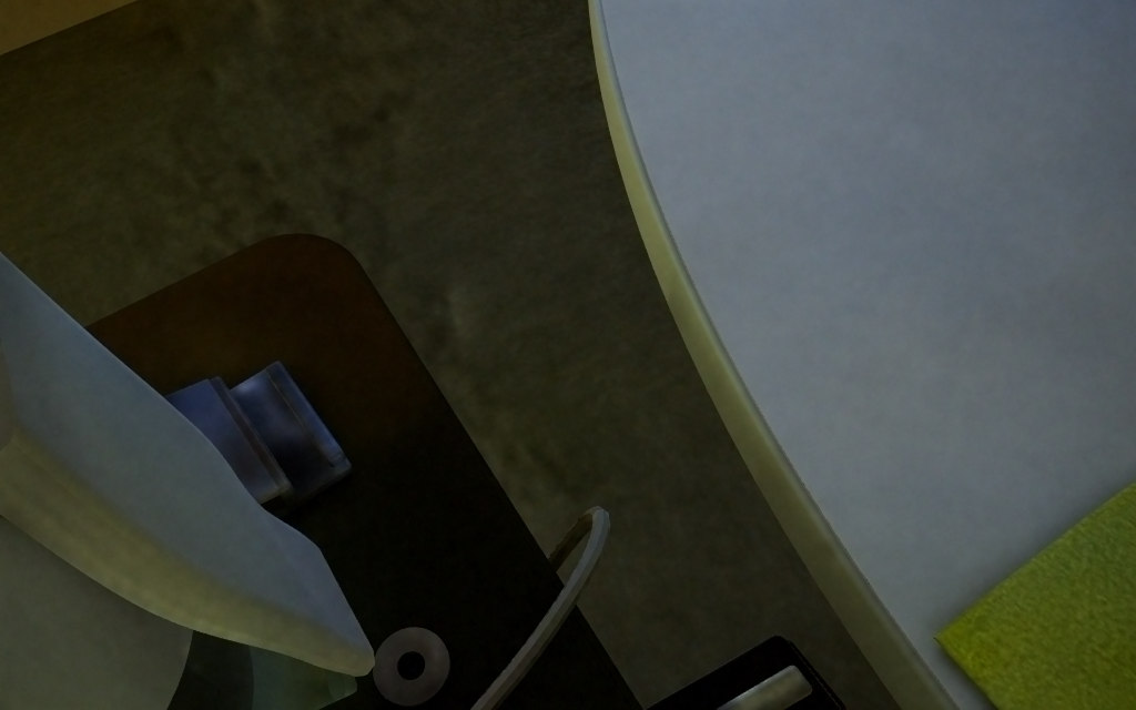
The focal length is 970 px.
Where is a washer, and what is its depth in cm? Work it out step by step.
Position in the image: (433, 648)
Endpoints: (383, 695), (440, 638)
Apparent size = √((440 − 383)² + (695 − 638)²) = 81 px
True size ≈ 1.9 cm
Depth = focal length × true size ÷ apparent size = 970 × 1.9 ÷ 81 = 22.8 cm
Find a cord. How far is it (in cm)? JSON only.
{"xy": [598, 535], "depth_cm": 24.5}
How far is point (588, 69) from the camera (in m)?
1.399
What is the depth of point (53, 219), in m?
1.288
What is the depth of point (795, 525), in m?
0.294
